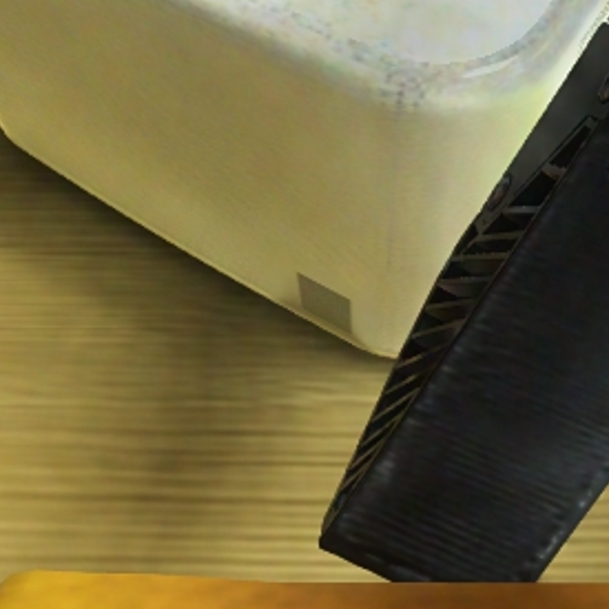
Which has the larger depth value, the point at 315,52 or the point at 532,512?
The point at 315,52
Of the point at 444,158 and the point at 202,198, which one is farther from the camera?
The point at 202,198
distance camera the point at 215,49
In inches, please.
9.8 inches
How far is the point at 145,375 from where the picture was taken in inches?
14.7 inches
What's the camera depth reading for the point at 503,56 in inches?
8.9 inches
